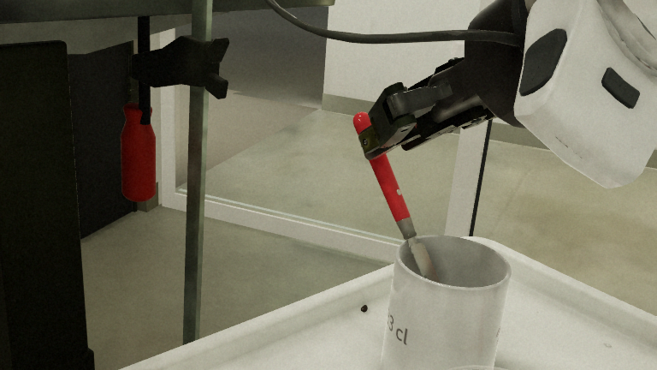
What's the camera depth reading for the knife at (402,216)?
=> approx. 0.48m
the depth at pixel (295,269)?
=> approx. 2.14m
depth of pixel (212,278)
=> approx. 2.05m
How far off is pixel (295,269) from the knife at (402,216)?
=> approx. 1.69m
